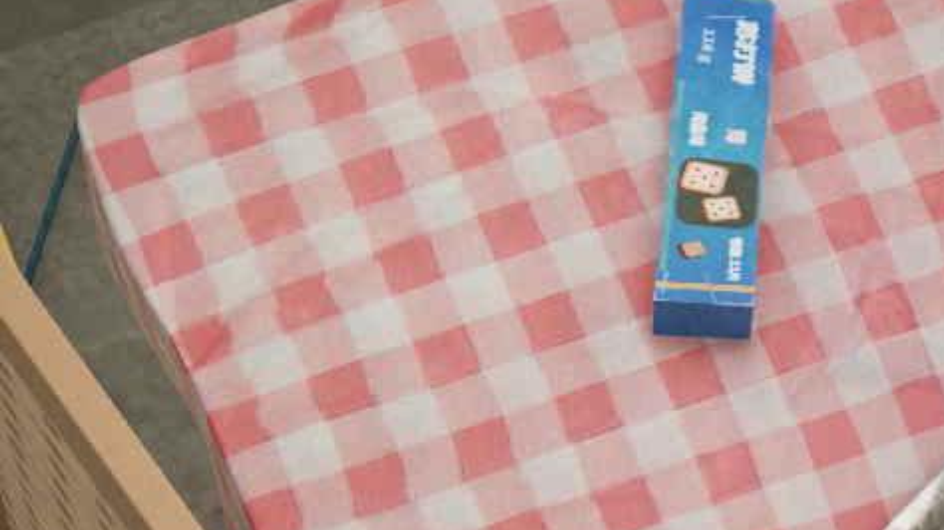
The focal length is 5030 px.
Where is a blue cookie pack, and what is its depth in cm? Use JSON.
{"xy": [737, 46], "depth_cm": 287.4}
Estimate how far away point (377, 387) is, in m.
2.81
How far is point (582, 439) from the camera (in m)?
2.80
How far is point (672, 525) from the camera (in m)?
2.78
